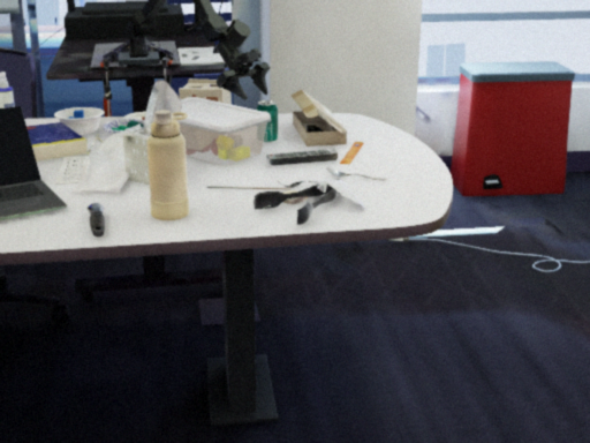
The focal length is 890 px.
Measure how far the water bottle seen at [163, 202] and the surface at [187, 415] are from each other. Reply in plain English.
Somewhere around 2.8 feet.
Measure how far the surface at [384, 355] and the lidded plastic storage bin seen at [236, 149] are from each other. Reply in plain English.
Somewhere around 3.1 feet.
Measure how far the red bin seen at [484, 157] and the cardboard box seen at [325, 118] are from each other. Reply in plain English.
Somewhere around 6.5 feet.
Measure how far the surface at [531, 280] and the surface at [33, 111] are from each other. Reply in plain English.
Somewhere around 6.7 feet.
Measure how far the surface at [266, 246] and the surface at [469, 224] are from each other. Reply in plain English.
Somewhere around 7.5 feet.
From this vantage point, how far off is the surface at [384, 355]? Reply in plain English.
The depth is 9.9 feet.
